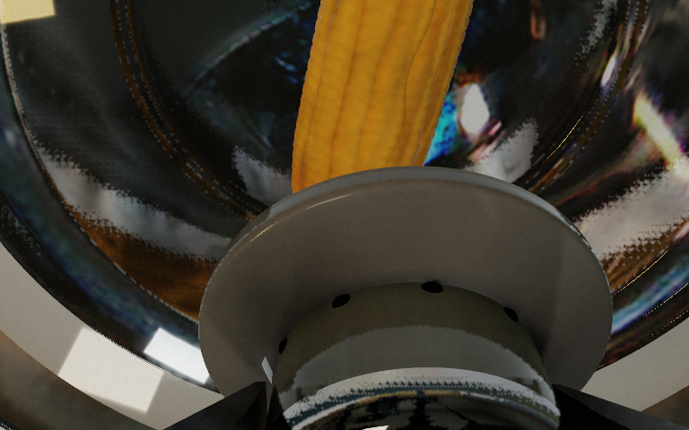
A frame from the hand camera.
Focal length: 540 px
- Depth of the spot at (x=551, y=403) from the viewer? Report lengths in centimeters. Format: JSON
- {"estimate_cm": 6.7}
- From the camera, how far is the spot at (x=307, y=368)? Report lengths in centimeters. Format: JSON
- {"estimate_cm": 7.1}
- Please give distance of the spot at (x=313, y=218) from the spot at (x=265, y=363). Report lengths in centimeters. Format: JSON
- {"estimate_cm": 2.8}
- What's the depth to the spot at (x=597, y=417)? Report lengths in centimeters. Format: JSON
- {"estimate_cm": 6.8}
